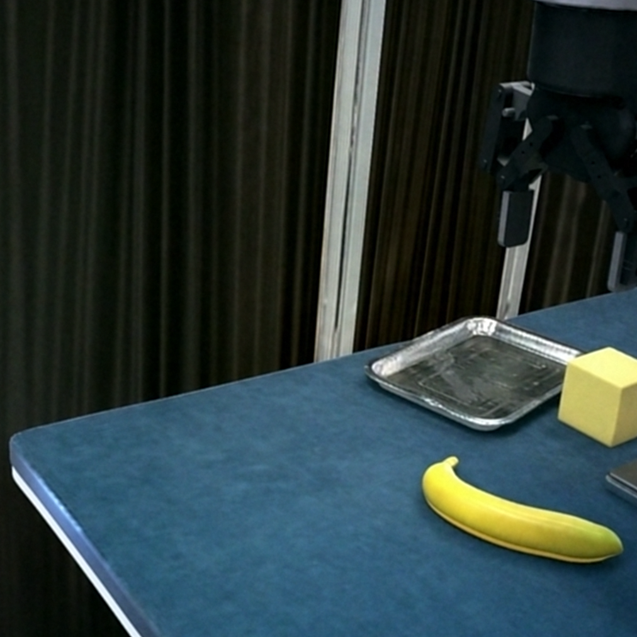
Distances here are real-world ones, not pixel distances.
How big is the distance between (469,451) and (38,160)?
503 millimetres

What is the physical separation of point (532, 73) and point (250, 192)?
59.6 centimetres

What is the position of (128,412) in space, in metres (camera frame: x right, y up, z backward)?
(-0.190, -0.094, -1.059)

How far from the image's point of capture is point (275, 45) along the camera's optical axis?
112.8cm

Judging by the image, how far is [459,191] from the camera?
1487mm

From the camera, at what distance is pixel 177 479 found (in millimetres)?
952

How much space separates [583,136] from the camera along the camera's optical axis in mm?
614

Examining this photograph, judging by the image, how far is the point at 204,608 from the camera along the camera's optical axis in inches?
31.14

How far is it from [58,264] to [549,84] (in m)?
0.609

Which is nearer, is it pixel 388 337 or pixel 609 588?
pixel 609 588

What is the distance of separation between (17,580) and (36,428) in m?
0.249

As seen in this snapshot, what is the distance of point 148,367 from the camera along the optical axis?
3.862ft

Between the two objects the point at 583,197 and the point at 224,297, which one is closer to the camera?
the point at 224,297

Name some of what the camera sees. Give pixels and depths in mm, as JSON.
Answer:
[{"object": "yellow banana", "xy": [476, 515], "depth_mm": 891}, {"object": "silver metal tray", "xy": [509, 362], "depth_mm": 1236}, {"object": "yellow cube block", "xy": [615, 386], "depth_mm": 1046}]

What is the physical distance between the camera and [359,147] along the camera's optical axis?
48.86 inches

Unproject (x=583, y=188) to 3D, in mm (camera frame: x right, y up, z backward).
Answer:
(409, 201, -1633)

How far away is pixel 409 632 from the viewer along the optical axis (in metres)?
0.783

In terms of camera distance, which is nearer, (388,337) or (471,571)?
(471,571)
